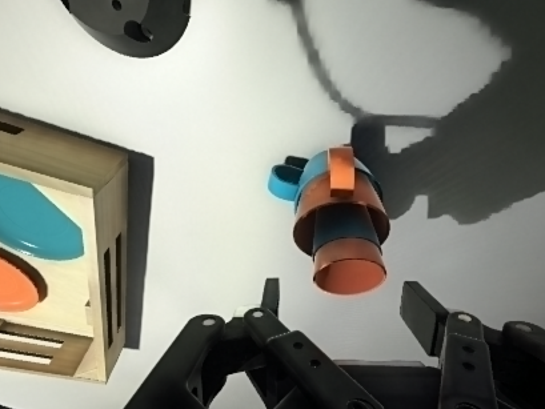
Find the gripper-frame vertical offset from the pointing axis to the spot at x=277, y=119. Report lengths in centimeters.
Up: 9.7 cm
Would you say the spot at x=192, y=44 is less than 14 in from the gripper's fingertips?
Yes
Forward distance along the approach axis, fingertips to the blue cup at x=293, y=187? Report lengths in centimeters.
About 3.6 cm
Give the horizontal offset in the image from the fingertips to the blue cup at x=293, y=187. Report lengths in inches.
Left: 1.0 in
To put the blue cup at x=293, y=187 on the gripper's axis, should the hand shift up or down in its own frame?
Up
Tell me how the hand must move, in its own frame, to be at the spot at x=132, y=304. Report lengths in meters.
Left: 0.204 m, down: 0.087 m and forward: 0.143 m
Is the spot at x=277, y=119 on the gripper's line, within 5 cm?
No
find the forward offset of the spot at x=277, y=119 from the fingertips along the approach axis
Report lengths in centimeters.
About 6.0 cm
